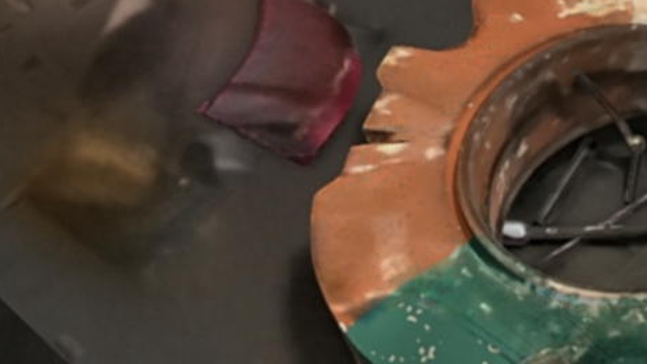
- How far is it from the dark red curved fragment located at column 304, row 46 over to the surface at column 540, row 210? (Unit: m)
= 0.31
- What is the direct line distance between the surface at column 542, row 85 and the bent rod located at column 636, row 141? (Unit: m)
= 0.12
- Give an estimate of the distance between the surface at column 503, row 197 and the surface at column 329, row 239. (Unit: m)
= 0.18
